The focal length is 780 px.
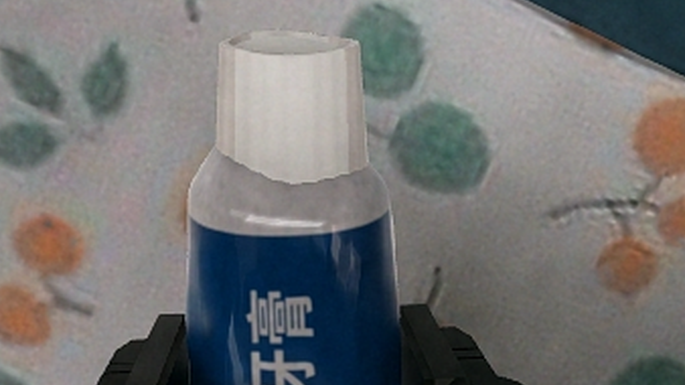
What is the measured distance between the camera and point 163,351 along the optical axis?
0.132m

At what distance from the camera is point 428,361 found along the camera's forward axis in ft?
0.414

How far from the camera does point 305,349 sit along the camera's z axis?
0.408 feet

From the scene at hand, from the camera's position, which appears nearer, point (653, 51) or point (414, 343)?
point (414, 343)

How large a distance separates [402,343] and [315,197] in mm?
37

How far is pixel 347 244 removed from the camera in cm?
12.2

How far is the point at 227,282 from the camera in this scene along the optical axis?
0.122 m

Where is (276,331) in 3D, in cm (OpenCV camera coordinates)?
(-1.1, 2.2, 12.3)

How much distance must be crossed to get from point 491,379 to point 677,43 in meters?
0.204

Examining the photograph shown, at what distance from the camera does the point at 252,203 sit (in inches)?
4.71

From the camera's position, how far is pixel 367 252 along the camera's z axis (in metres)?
0.125

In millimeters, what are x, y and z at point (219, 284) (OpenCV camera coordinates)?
(-20, 15, 123)

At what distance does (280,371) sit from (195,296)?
1.9 centimetres

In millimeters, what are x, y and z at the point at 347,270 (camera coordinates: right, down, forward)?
(1, 12, 123)

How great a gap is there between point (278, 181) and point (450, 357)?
4.0cm

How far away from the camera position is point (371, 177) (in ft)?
0.424

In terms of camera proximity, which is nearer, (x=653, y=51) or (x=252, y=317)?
(x=252, y=317)

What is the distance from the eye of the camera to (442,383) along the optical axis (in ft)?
0.394

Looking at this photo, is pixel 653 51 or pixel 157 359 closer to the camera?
pixel 157 359
